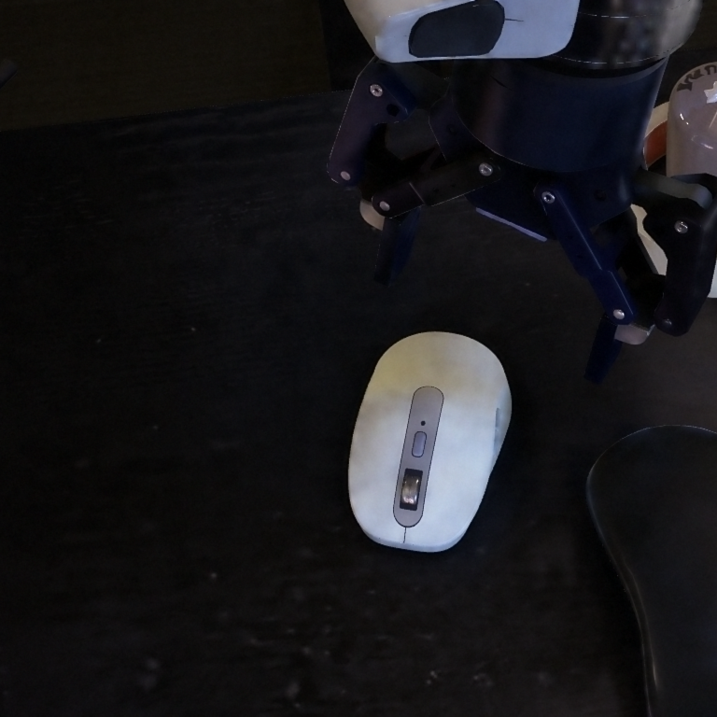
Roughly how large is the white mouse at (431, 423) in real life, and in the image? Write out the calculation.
Real span ~ 9.9 cm
Edge pixels: (391, 546), (461, 335)
Apparent span = sqrt((461 - 391)**2 + (546 - 335)**2) = 222 px
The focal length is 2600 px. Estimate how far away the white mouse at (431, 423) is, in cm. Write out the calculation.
Depth = focal length * real span / apparent span = 2600 * 9.9 / 222 = 115.9 cm
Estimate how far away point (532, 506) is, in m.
1.100
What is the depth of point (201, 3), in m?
2.203
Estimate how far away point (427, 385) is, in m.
1.096
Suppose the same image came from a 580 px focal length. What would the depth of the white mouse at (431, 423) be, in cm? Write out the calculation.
Depth = focal length * real span / apparent span = 580 * 9.9 / 222 = 25.9 cm
